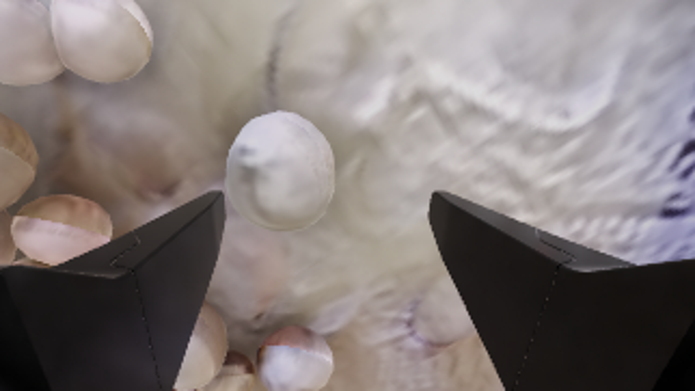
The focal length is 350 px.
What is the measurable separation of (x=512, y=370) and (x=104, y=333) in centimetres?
8.2

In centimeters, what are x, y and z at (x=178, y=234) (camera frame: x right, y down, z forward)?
(-3.8, 0.8, 7.4)

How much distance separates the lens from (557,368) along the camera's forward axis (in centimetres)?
7.3

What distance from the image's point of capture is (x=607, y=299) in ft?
0.201

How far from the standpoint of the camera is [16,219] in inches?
5.22

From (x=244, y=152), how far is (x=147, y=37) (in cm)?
5.4

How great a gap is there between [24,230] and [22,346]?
130mm

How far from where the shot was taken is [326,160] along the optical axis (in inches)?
5.52

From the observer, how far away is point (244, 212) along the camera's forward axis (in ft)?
0.472

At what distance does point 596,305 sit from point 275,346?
0.510ft

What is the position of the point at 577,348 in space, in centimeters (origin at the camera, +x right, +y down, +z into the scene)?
(3.9, 2.6, 6.8)

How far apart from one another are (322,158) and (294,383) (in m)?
0.116

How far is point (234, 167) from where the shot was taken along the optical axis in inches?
5.32

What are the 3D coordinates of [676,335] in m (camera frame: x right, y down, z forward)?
(0.043, 0.018, 0.053)

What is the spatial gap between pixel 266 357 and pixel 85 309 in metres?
0.152

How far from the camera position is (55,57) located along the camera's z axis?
11.0cm

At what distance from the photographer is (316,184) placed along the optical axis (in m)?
0.138

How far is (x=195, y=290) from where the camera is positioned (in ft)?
0.282
